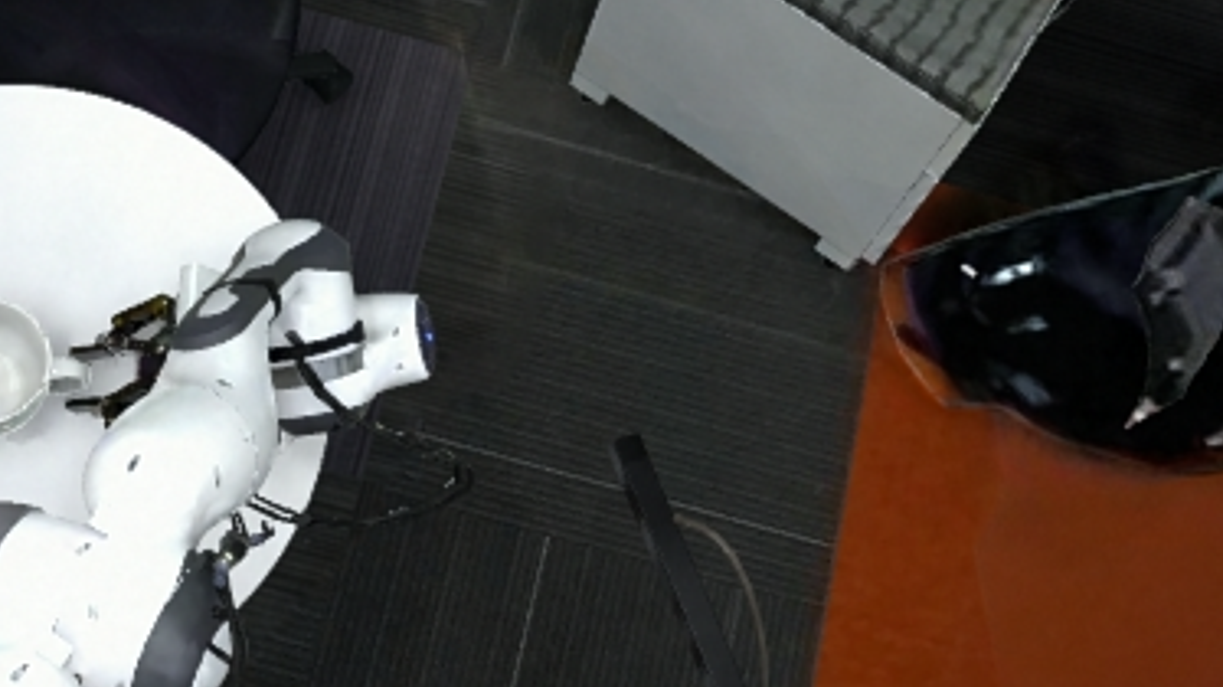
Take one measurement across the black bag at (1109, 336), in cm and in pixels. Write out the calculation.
True span ≈ 36.1 cm
Edges: (1077, 200), (1140, 464)
Span in pixels = √((1140 - 1077)² + (464 - 200)²) = 271 px
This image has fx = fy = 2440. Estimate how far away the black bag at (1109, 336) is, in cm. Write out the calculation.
Distance from the camera = focal length × true span / span in pixels = 2440 × 36.1 / 271 = 325.0 cm
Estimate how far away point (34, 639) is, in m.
1.679
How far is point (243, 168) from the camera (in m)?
3.199
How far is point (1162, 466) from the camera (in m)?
3.223
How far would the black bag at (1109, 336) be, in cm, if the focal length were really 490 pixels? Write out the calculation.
Distance from the camera = focal length × true span / span in pixels = 490 × 36.1 / 271 = 65.3 cm
